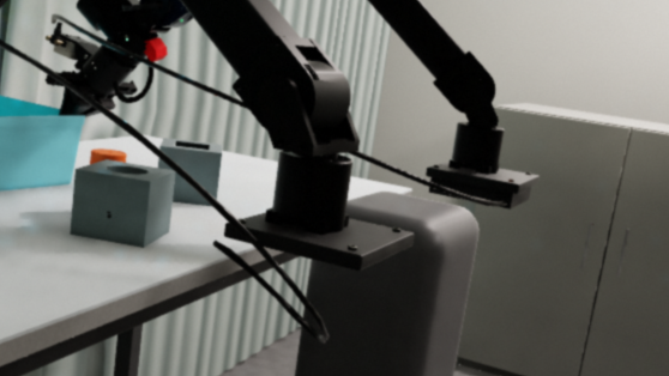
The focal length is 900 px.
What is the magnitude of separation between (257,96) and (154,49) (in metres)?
0.546

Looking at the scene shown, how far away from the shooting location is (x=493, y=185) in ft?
3.751

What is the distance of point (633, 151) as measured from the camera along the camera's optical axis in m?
2.631

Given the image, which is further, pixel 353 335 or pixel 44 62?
pixel 44 62

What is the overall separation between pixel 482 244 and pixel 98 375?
1.336 metres

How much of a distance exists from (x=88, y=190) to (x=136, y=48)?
0.928ft

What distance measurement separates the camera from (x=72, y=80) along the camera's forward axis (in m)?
1.253

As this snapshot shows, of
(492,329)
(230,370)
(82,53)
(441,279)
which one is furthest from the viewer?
(492,329)

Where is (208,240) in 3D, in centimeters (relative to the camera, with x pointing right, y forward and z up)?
(-15.7, 110.7, -6.5)

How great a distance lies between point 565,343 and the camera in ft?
9.062

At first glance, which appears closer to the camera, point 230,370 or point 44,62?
point 44,62

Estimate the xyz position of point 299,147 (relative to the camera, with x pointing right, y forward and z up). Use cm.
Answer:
(-2.8, 70.3, 3.1)

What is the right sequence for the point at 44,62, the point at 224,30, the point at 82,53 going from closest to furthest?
the point at 224,30 → the point at 82,53 → the point at 44,62

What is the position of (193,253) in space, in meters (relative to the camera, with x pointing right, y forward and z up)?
(-0.164, 1.036, -0.076)

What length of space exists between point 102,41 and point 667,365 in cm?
210.7

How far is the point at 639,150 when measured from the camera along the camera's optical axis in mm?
2624

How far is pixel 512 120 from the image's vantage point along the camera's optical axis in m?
2.761

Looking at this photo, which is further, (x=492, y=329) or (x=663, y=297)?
(x=492, y=329)

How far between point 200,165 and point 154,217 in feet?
0.833

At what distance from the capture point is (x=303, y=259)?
2.971 metres

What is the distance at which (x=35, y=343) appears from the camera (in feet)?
2.425

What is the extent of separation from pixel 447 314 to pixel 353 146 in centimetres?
28.1

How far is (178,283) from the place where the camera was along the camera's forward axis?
948 millimetres
